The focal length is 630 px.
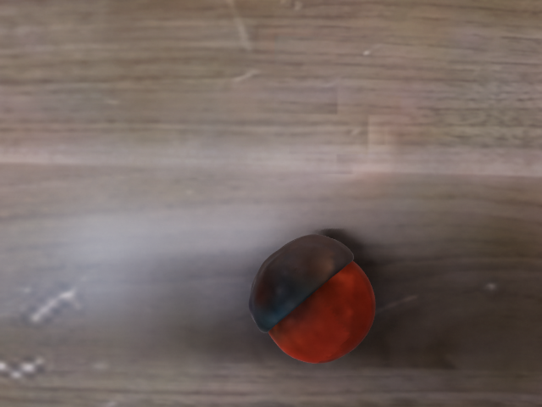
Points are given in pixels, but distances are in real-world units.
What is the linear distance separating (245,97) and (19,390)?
0.486ft

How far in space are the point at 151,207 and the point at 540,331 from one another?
6.44 inches

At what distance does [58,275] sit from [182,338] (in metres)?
0.06

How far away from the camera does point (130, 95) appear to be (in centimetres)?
25.7

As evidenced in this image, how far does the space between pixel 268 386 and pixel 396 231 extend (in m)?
0.08

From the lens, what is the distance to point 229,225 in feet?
0.84

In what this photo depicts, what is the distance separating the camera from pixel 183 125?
257mm

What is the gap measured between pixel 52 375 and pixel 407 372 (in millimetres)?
142

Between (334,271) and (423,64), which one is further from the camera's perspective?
(423,64)

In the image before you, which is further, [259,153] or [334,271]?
[259,153]

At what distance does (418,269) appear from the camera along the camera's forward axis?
254 millimetres

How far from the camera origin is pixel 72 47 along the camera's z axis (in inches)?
10.15

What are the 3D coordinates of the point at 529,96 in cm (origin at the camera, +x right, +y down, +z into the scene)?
(10.4, -4.3, 25.5)

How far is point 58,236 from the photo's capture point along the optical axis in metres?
0.26

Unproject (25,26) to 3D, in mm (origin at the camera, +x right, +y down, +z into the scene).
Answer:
(-100, -72, 258)

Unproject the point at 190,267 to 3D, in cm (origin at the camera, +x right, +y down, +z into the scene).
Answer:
(-3.2, 2.6, 25.5)

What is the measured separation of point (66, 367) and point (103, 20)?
0.462ft

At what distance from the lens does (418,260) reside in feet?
0.83

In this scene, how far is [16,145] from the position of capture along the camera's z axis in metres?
0.26

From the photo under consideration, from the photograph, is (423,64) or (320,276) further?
(423,64)

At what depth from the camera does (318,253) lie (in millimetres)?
217
